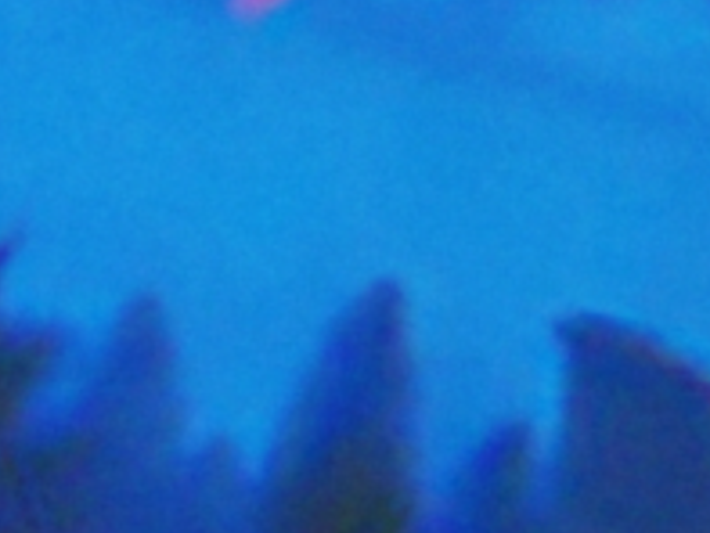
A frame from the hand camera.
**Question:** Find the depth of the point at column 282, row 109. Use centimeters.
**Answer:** 38.1

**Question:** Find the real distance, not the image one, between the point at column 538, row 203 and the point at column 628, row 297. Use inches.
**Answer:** 0.8

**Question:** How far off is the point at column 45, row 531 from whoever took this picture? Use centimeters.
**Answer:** 38.9

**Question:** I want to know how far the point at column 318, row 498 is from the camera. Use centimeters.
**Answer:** 38.9

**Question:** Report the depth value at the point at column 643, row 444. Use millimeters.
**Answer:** 389

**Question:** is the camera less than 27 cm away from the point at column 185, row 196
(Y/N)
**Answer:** N.

